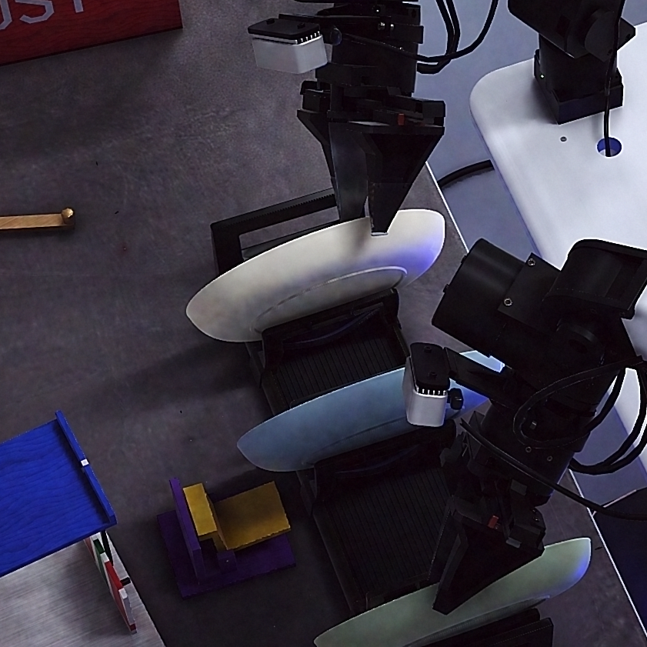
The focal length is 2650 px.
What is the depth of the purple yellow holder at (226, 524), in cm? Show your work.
Physical size ≈ 9.1 cm
Edges: (164, 543), (283, 507)
Apparent size = √((283 − 164)² + (543 − 507)²) = 124 px
Distance = focal length × physical size ÷ apparent size = 2650 × 9.1 ÷ 124 = 194.5 cm
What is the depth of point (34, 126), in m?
2.12
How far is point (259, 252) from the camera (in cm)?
199.4
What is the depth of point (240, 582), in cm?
187.2
